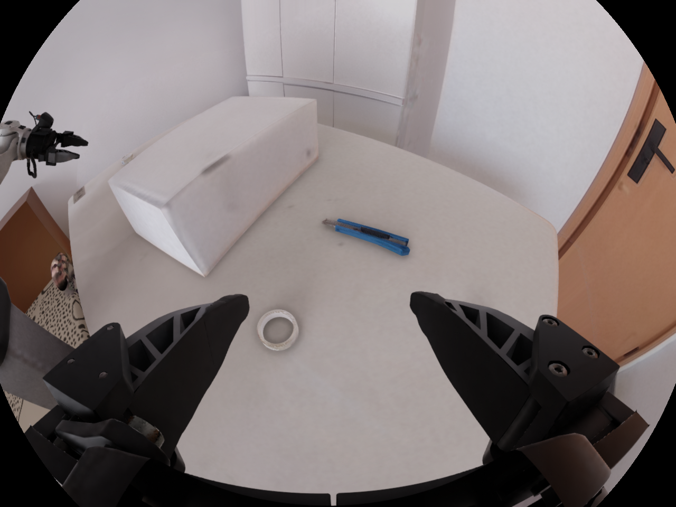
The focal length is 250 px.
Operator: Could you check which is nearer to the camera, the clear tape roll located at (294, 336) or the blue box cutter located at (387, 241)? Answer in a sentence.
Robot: Between the clear tape roll located at (294, 336) and the blue box cutter located at (387, 241), the lens is nearest to the clear tape roll.
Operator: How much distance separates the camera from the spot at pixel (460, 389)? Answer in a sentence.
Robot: In camera coordinates, the spot at pixel (460, 389) has a depth of 6.8 cm.
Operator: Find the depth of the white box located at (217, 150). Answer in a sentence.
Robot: In camera coordinates, the white box located at (217, 150) has a depth of 27.9 cm.
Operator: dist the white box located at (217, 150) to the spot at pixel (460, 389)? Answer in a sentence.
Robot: distance from the white box located at (217, 150) to the spot at pixel (460, 389) is roughly 34.0 cm
